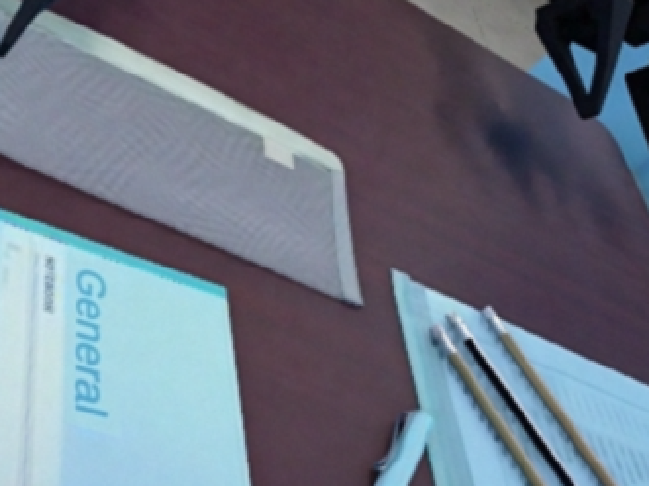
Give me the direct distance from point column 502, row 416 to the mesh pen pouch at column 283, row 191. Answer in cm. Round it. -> 17
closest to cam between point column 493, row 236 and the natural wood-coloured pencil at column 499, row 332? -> natural wood-coloured pencil at column 499, row 332
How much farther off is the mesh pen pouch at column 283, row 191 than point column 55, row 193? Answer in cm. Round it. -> 11
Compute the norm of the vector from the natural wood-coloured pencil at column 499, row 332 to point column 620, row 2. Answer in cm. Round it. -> 24
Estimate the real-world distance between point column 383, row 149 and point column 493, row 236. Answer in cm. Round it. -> 9
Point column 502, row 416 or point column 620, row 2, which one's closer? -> point column 502, row 416
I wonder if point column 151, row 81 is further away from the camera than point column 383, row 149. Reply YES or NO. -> NO
